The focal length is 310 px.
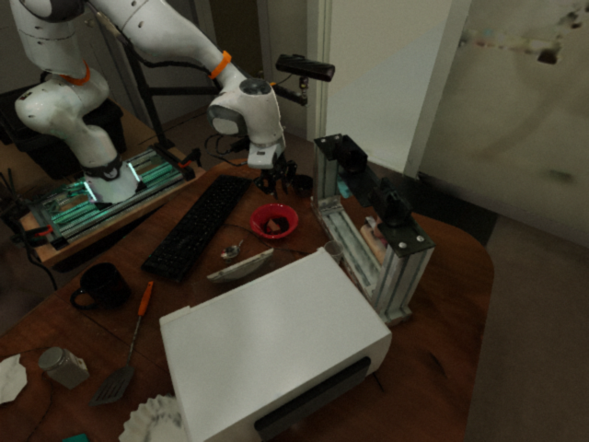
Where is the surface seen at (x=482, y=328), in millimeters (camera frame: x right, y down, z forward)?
(447, 254, 746)

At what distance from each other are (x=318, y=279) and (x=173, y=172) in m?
0.816

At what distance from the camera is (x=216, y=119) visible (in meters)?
0.741

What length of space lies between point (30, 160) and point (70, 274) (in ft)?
2.594

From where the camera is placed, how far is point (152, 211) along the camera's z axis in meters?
1.161

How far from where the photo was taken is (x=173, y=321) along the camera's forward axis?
1.853 feet

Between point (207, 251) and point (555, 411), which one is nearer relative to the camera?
point (207, 251)

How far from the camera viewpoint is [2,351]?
29.18 inches

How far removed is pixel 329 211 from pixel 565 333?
1435 mm

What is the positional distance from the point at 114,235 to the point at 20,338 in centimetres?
41.2

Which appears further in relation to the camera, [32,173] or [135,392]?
[32,173]

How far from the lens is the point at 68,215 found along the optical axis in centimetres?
103.5

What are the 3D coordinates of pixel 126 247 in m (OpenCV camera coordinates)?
(-0.511, 0.080, 0.955)

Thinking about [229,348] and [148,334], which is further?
[148,334]

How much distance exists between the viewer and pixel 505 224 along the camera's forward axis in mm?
2016

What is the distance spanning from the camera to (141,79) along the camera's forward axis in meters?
1.153

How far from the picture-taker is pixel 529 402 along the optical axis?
1.317 meters
